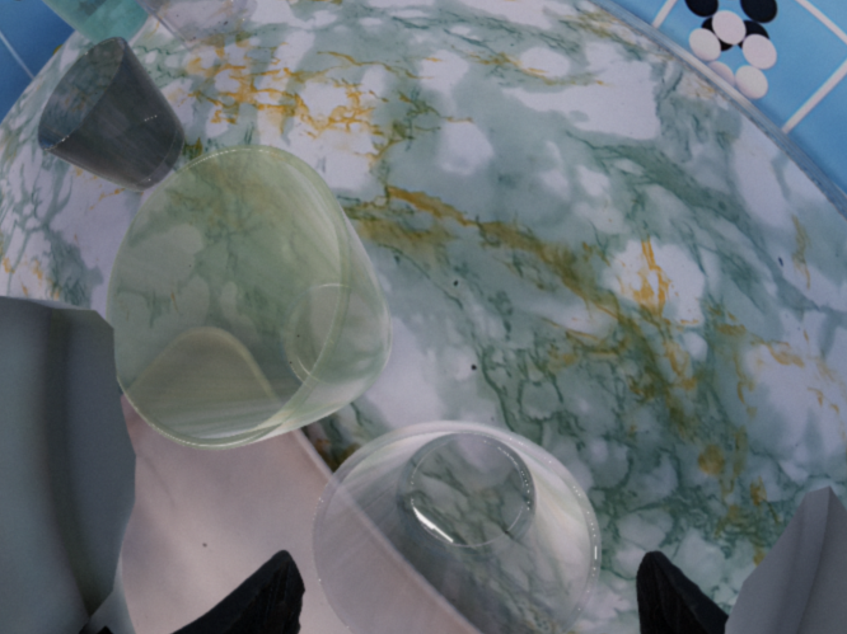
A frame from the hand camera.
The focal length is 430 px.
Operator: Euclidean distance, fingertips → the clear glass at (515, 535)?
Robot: 67 millimetres
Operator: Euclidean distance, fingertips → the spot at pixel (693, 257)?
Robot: 171 millimetres
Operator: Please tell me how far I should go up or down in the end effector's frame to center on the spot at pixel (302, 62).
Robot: 162 millimetres up
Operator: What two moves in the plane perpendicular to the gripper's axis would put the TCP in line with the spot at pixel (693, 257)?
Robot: 107 millimetres to the right, 55 millimetres up
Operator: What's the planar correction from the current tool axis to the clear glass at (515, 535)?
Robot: 18 millimetres to the right, 42 millimetres down
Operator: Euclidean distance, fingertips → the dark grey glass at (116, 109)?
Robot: 248 millimetres
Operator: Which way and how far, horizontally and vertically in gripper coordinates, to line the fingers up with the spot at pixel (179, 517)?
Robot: 149 millimetres to the left, 60 millimetres down
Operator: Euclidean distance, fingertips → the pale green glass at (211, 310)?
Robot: 124 millimetres
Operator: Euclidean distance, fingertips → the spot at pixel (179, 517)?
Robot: 169 millimetres
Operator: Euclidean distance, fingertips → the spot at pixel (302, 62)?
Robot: 275 millimetres
